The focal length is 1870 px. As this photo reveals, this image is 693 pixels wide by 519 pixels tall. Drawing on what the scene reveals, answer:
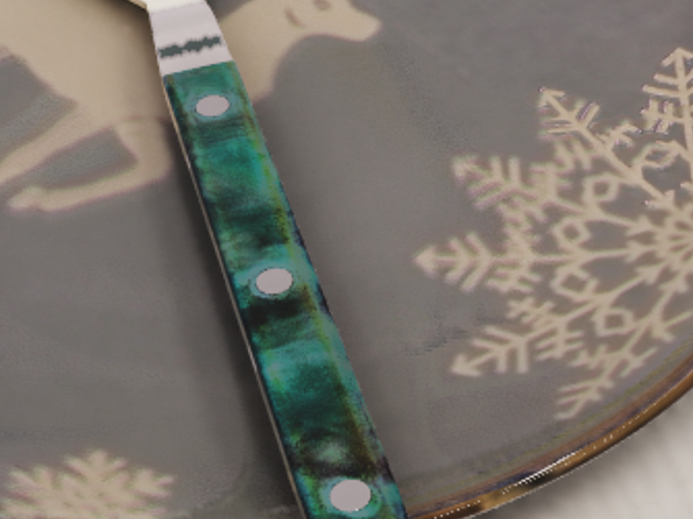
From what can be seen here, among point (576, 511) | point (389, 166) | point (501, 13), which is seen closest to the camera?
point (576, 511)

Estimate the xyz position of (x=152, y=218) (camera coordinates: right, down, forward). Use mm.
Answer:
(-35, -7, 335)

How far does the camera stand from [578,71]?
13.95 inches

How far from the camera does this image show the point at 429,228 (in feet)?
1.079

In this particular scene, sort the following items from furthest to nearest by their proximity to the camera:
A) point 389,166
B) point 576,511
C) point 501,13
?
1. point 501,13
2. point 389,166
3. point 576,511

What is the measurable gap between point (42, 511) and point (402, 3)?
0.140 metres

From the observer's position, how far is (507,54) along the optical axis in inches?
14.16

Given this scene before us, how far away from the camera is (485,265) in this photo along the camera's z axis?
32.1 cm

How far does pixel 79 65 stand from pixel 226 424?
9.8 centimetres

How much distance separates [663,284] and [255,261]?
0.222 ft

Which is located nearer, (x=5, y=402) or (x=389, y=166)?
(x=5, y=402)

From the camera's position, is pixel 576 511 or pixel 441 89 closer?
pixel 576 511

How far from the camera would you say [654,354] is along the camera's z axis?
0.293 meters

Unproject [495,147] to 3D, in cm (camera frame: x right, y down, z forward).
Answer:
(2.7, -2.0, 34.2)

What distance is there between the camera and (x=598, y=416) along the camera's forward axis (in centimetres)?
28.2

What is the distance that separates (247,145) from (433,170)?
0.122 ft

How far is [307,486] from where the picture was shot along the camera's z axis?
0.266 metres

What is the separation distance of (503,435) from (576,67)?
96mm

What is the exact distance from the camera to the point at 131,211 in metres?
0.337

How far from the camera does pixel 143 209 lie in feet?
1.105

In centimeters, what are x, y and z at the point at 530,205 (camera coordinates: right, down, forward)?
(3.3, -1.0, 33.1)

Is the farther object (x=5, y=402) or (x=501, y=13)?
(x=501, y=13)

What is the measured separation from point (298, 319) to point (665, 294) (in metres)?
0.062
